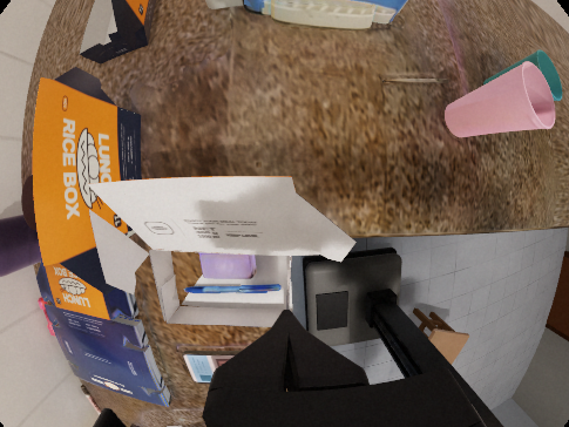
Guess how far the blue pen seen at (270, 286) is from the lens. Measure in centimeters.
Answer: 32.8 centimetres.
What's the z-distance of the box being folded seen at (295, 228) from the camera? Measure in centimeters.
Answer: 21.4 centimetres from the camera.
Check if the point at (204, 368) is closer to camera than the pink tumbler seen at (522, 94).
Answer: No
